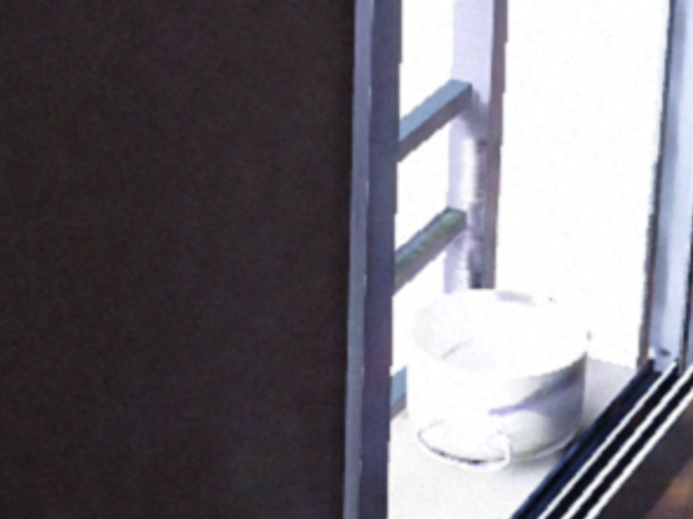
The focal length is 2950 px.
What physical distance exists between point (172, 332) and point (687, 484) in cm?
105.6

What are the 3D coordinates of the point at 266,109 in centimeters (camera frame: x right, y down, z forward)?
(-4.7, -8.9, 175.3)

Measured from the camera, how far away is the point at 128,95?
5.238 feet

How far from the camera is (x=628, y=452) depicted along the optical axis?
100.37 inches

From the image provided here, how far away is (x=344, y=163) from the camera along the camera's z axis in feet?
6.141

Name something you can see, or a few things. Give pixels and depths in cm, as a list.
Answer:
- white pot (506, 398): 256.8 cm

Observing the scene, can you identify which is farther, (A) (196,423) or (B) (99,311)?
(A) (196,423)

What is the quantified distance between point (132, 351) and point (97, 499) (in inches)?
3.37

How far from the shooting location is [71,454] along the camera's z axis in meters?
1.631

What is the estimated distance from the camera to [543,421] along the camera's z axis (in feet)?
8.501

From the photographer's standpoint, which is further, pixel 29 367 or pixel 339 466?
pixel 339 466

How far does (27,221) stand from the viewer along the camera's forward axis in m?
1.530

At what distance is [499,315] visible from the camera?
8.894ft

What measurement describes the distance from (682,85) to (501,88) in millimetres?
181

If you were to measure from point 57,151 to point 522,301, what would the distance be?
1.203 m

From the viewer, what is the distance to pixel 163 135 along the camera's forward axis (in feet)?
5.391

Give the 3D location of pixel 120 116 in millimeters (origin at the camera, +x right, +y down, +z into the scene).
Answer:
(-121, -77, 1595)
